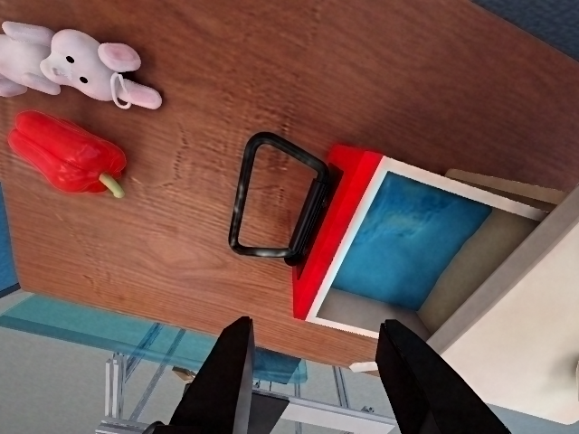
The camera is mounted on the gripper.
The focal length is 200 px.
Judging by eye, the plush animal located at 75,57 is 12.7 cm from the camera.
The distance between the lens and the drawer located at 311,262 is 12.8 cm.
Measured from the camera, point 287,231 is 20.6 cm away.
The bell pepper located at 50,153 sits 13.6 cm from the camera.
